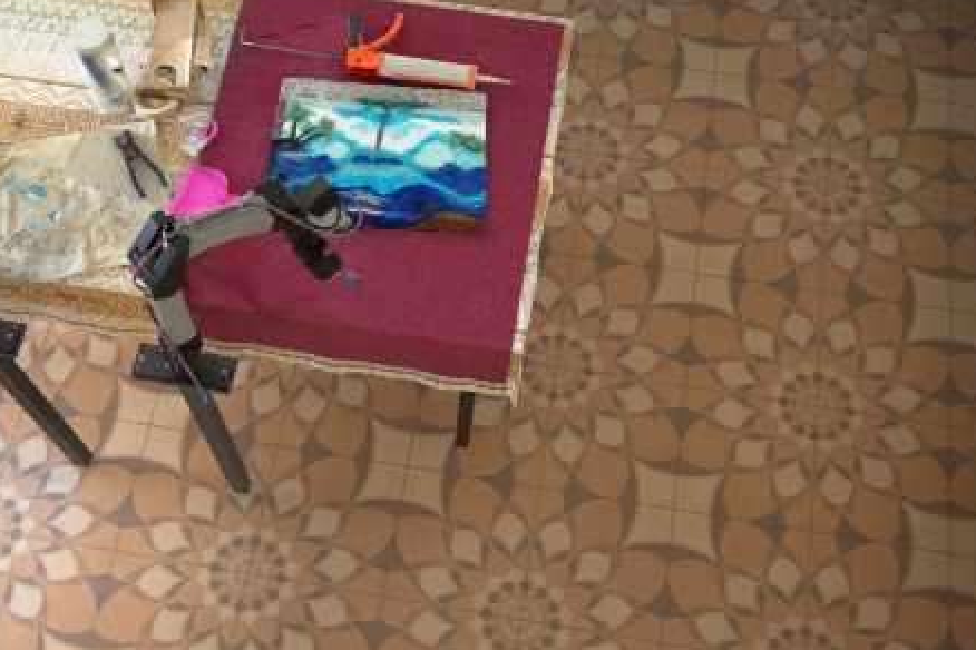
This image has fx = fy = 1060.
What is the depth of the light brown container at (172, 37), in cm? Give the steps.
Physical size ≈ 14.4 cm
Opposite edges: (149, 34), (211, 42)
Size in the image = √((211 - 149)² + (42 - 34)²) = 63 px
Depth = focal length × physical size / size in the image = 1060 × 14.4 / 63 = 242.3 cm
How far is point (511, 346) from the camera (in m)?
2.217
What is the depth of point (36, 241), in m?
2.314
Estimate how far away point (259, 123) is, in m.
2.418
